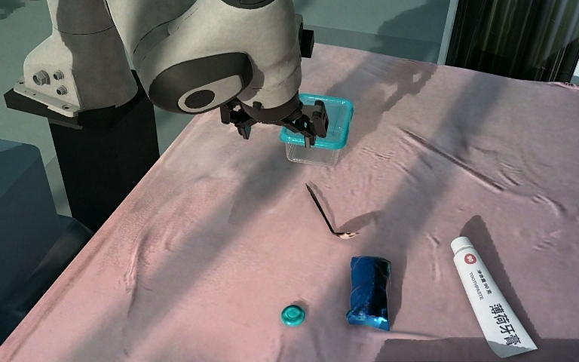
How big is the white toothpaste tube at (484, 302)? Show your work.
Actual span ≈ 15.2 cm
Edges: (455, 255), (517, 354)
Apparent span = √((517 − 455)² + (354 − 255)²) = 117 px
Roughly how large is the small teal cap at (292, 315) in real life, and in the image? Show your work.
Actual span ≈ 3.0 cm
Edges: (281, 315), (305, 315)
Apparent span = 305 − 281 = 24 px
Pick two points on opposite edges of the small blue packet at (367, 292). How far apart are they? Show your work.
Actual span ≈ 5.0 cm
Edges: (350, 292), (388, 293)
Apparent span = √((388 − 350)² + (293 − 292)²) = 38 px
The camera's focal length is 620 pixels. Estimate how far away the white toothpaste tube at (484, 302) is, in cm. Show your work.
Depth = focal length × actual span / apparent span = 620 × 15.2 / 117 = 80.5 cm
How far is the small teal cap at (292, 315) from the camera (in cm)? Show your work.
Depth = focal length × actual span / apparent span = 620 × 3.0 / 24 = 77.5 cm
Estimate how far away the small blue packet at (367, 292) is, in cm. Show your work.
Depth = focal length × actual span / apparent span = 620 × 5.0 / 38 = 81.6 cm
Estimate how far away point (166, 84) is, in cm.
61.7
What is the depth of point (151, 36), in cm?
62.4
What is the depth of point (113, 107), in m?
1.110
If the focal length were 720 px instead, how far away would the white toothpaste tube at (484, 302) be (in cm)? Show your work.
Depth = focal length × actual span / apparent span = 720 × 15.2 / 117 = 93.5 cm
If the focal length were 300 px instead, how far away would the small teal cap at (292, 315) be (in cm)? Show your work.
Depth = focal length × actual span / apparent span = 300 × 3.0 / 24 = 37.5 cm
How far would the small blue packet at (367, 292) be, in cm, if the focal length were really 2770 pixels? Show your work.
Depth = focal length × actual span / apparent span = 2770 × 5.0 / 38 = 364.5 cm
